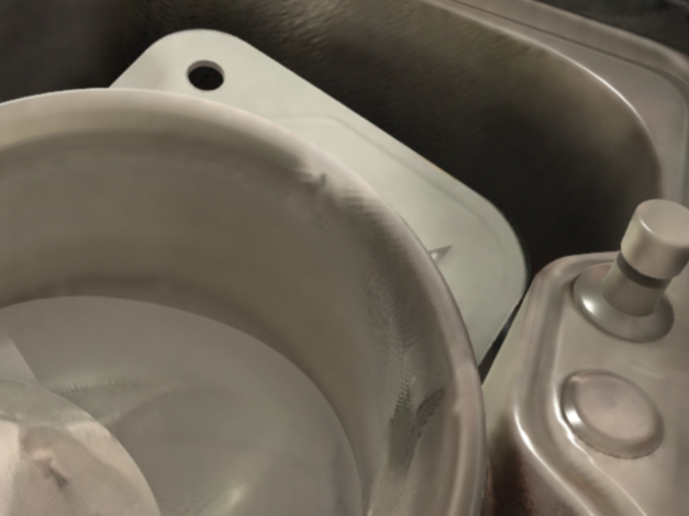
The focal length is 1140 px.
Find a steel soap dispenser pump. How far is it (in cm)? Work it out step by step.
Location: (608, 289)
Opposite edges: (580, 275), (673, 324)
Size in the image = sqrt((673 - 580)^2 + (324 - 275)^2) = 105 px
True size: about 4.1 cm
Depth = focal length * true size / size in the image = 1140 * 4.1 / 105 = 44.5 cm
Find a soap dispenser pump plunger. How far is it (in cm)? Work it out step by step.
Location: (663, 255)
Opposite edges: (655, 199), (675, 276)
Size in the image = sqrt((675 - 655)^2 + (276 - 199)^2) = 80 px
True size: about 3.1 cm
Depth = focal length * true size / size in the image = 1140 * 3.1 / 80 = 44.2 cm
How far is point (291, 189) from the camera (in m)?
0.475
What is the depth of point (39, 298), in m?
0.548
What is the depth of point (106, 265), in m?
0.546
